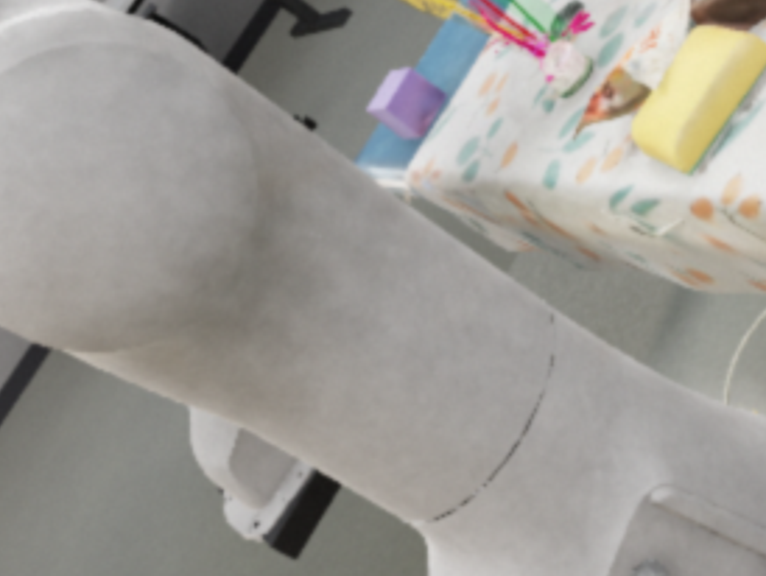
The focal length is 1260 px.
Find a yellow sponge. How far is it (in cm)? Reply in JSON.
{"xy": [708, 51], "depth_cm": 82.9}
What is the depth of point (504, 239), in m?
1.26
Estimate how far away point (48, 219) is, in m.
0.35
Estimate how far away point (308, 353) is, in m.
0.45
